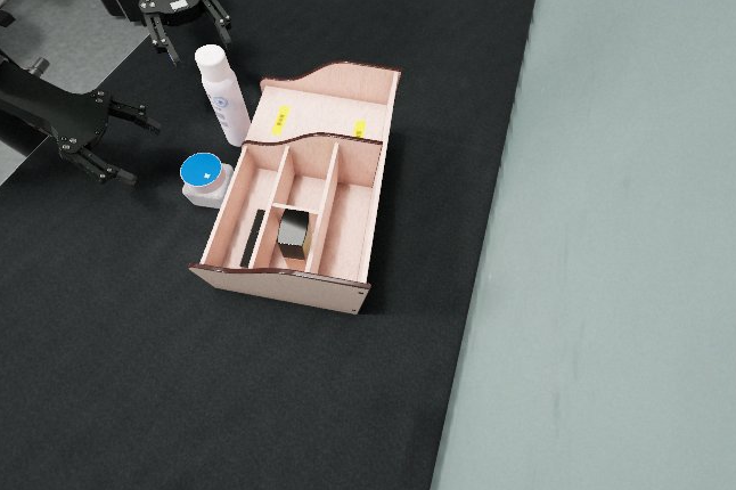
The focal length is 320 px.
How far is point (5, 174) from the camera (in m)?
1.31
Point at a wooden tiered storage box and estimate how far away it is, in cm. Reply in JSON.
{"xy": [293, 162], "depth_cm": 40.9}
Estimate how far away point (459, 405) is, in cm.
37.1
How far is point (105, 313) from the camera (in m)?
0.40
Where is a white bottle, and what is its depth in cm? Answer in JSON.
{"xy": [235, 128], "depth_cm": 46.4}
